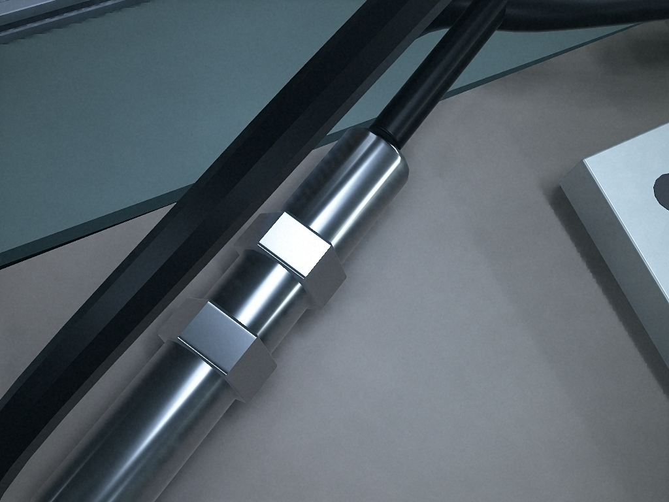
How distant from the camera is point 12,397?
10.8 cm

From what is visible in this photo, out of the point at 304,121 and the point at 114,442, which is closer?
the point at 304,121

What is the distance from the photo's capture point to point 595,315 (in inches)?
8.55

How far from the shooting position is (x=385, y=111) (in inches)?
7.97

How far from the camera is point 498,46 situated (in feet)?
2.007

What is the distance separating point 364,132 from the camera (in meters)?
0.202

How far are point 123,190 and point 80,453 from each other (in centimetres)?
38.1

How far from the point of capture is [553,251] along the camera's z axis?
0.222 metres

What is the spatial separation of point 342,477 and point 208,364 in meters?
0.046

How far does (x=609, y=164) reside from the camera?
0.213 m

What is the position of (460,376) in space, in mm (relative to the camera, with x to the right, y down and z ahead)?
(33, 32, 206)

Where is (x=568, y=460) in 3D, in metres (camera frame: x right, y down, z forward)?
(0.059, 0.053, 0.202)

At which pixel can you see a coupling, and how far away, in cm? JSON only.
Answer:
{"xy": [290, 240], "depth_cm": 18.6}

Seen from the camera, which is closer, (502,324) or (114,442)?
(114,442)

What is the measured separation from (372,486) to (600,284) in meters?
0.085

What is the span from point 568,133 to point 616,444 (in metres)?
0.090

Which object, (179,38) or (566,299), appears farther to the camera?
(179,38)

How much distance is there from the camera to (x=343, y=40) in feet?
0.342
